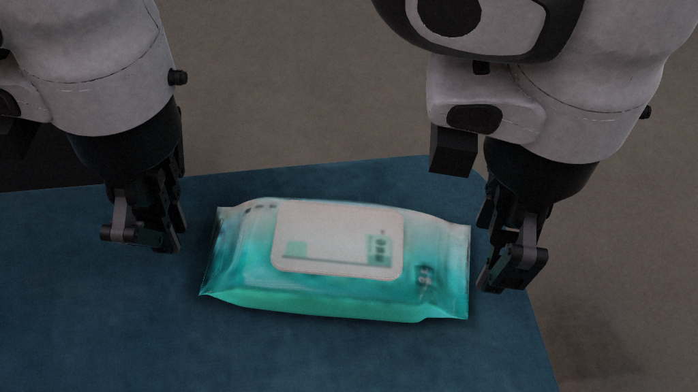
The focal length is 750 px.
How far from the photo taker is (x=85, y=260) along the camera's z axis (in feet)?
2.12

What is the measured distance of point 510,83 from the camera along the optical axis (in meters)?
0.44

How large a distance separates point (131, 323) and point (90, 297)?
0.04m

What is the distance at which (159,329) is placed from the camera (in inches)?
24.01

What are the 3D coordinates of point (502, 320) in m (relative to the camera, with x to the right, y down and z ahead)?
(0.126, 0.103, 0.621)

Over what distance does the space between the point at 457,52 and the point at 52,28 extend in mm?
214

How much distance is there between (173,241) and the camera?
0.61 meters

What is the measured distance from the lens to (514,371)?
1.948ft

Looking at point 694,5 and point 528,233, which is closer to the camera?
point 694,5

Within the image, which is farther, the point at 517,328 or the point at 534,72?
the point at 517,328

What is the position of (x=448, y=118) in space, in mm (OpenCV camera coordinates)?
(60, -47, 451)

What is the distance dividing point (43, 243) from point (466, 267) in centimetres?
36.5

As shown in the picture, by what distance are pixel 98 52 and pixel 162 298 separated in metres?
0.27

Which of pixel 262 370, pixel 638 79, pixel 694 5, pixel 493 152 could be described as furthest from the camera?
pixel 262 370

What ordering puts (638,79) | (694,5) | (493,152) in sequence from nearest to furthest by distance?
(694,5) → (638,79) → (493,152)

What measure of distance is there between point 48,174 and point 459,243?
48.0 cm

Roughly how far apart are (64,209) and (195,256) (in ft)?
0.44

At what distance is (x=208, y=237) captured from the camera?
2.182ft

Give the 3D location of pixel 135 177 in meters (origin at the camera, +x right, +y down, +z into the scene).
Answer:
(-0.146, -0.012, 0.517)

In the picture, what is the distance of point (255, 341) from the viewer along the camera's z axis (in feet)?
1.98

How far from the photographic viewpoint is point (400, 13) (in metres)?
0.39

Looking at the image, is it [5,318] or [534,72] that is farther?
[5,318]

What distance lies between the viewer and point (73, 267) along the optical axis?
0.64 m
